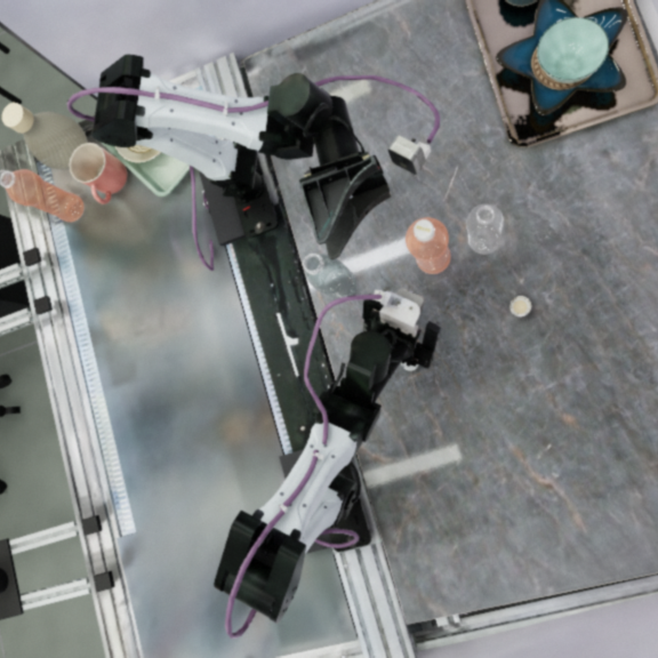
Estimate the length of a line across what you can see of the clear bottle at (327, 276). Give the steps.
Actual size ≈ 6.5 cm
Opposite edges: (316, 288), (342, 262)
Apparent size = √((342 − 316)² + (288 − 262)²) = 37 px
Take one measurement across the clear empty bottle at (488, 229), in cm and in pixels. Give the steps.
Actual size ≈ 5.3 cm
Opposite edges: (467, 229), (502, 229)
Apparent size = 502 − 467 = 35 px
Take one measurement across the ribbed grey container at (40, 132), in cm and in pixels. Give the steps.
Actual size ≈ 9.0 cm
Opposite edges: (29, 149), (54, 112)
Apparent size = √((54 − 29)² + (149 − 112)²) = 45 px
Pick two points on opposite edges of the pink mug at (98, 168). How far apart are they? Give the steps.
Actual size ≈ 8.3 cm
Opposite edges: (84, 183), (112, 155)
Apparent size = √((112 − 84)² + (183 − 155)²) = 40 px
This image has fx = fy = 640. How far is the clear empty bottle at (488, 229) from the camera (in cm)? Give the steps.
Depth = focal length × actual size ÷ apparent size = 640 × 5.3 ÷ 35 = 96.9 cm
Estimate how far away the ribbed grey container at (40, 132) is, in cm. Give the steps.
Depth = focal length × actual size ÷ apparent size = 640 × 9.0 ÷ 45 = 128.0 cm
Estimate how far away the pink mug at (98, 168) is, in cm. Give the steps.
Depth = focal length × actual size ÷ apparent size = 640 × 8.3 ÷ 40 = 132.8 cm
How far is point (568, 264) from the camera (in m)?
1.103
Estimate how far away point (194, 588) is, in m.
1.227
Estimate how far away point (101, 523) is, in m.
1.295
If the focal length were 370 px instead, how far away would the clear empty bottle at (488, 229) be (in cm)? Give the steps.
Depth = focal length × actual size ÷ apparent size = 370 × 5.3 ÷ 35 = 56.0 cm
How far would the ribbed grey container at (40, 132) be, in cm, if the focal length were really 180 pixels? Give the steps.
Depth = focal length × actual size ÷ apparent size = 180 × 9.0 ÷ 45 = 36.0 cm
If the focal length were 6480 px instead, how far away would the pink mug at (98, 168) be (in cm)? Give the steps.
Depth = focal length × actual size ÷ apparent size = 6480 × 8.3 ÷ 40 = 1344.6 cm
